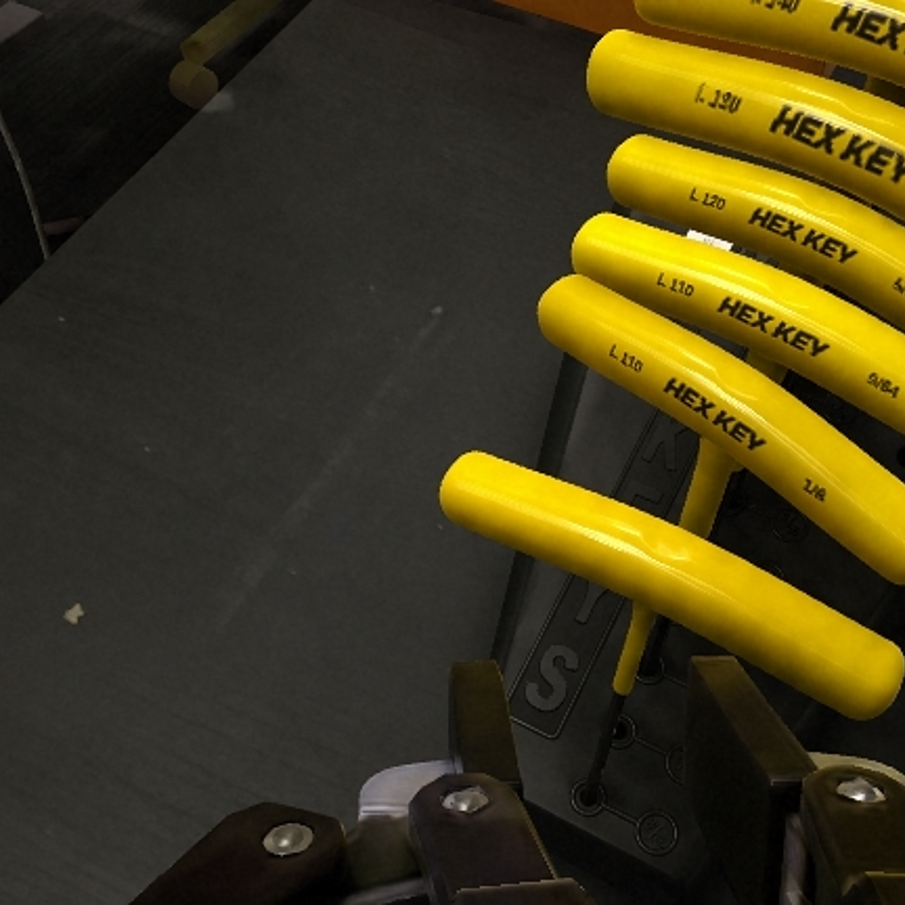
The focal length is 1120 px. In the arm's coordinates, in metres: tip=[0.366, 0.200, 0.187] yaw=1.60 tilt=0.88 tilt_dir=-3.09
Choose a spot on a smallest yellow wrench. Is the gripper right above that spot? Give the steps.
Smallest yellow wrench: at (510, 512)
Where the gripper would land: below the image
Error right in the image ≈ -0.009 m
Error up in the image ≈ 0.036 m
Image right, in the arm's axes = (cos(yaw), sin(yaw)) = (cos(1.60), sin(1.60)) = (-0.029, 1.000)
Image up, in the arm's axes = (-sin(yaw), cos(yaw)) = (-1.000, -0.029)
Move = error right * image right + error up * image up = -0.009 * (-0.029, 1.000) + 0.036 * (-1.000, -0.029) = (-0.036, -0.010) m
Goal = tip + move = (0.366, 0.200) + (-0.036, -0.010) = (0.330, 0.190) m
Length of the move = sqrt((-0.036)^2 + (-0.010)^2) = 0.037 m
Lined up (within 0.02 m)? 0.037 >= 0.02, so no
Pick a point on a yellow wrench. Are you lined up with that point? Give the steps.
Yellow wrench: at (631, 68)
Where the gripper would land: below the image
Error right in the image ≈ 0.016 m
Error up in the image ≈ 0.113 m
Image right, in the arm's axes = (cos(yaw), sin(yaw)) = (cos(1.60), sin(1.60)) = (-0.029, 1.000)
Image up, in the arm's axes = (-sin(yaw), cos(yaw)) = (-1.000, -0.029)
Move = error right * image right + error up * image up = 0.016 * (-0.029, 1.000) + 0.113 * (-1.000, -0.029) = (-0.113, 0.013) m
Goal = tip + move = (0.366, 0.200) + (-0.113, 0.013) = (0.253, 0.213) m
Length of the move = sqrt((-0.113)^2 + 0.013^2) = 0.114 m
Lined up (within 0.02 m)? 0.114 >= 0.02, so no
